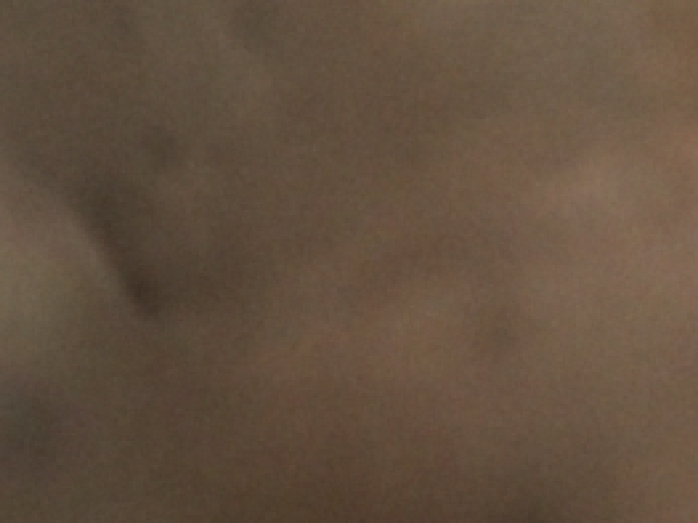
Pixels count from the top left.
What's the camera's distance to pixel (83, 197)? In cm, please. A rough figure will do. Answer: 26
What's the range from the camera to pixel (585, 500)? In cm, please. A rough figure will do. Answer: 24
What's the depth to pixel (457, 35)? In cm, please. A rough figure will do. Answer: 26
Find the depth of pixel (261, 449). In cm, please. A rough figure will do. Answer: 25
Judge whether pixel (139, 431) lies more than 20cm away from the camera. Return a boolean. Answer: true
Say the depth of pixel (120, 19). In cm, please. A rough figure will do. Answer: 26
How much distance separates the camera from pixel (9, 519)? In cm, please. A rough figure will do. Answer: 25
